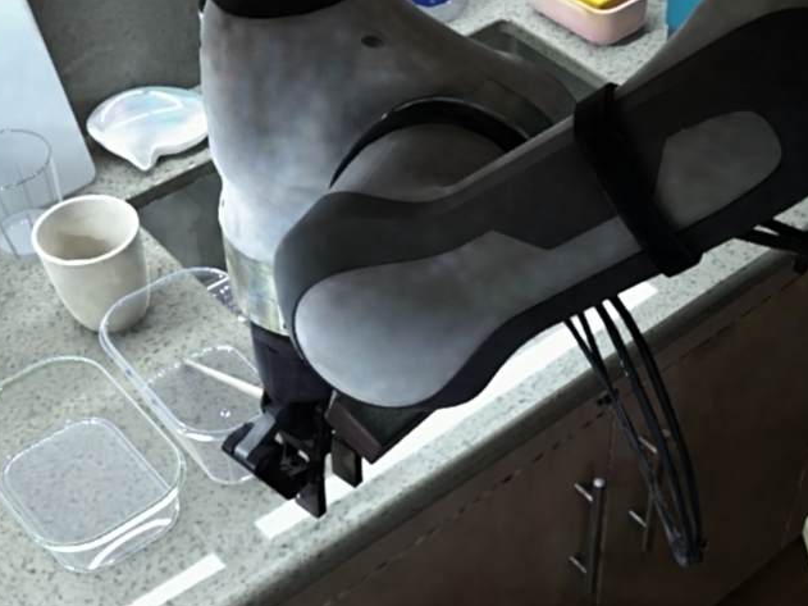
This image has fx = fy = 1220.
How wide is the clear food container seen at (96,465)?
approximately 129 mm
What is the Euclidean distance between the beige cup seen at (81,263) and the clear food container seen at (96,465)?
approximately 175 mm
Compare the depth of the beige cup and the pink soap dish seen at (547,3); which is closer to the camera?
the beige cup
